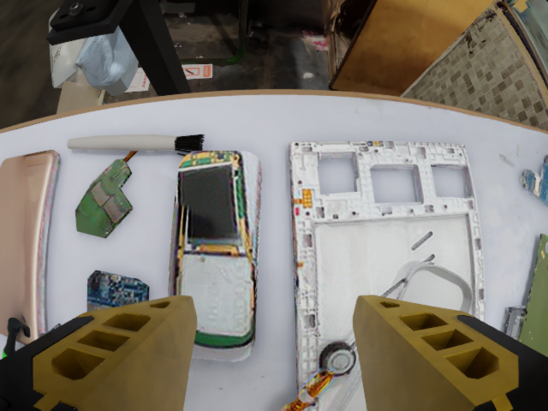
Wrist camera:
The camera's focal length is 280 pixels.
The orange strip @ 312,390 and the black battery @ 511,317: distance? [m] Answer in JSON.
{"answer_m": 0.146}

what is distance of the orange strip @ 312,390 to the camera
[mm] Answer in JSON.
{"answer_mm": 117}

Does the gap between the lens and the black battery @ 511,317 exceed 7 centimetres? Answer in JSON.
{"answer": true}

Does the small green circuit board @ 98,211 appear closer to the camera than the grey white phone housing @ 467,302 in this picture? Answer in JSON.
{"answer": false}

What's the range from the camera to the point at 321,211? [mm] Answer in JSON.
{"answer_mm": 148}

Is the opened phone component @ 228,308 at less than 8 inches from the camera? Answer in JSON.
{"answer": true}

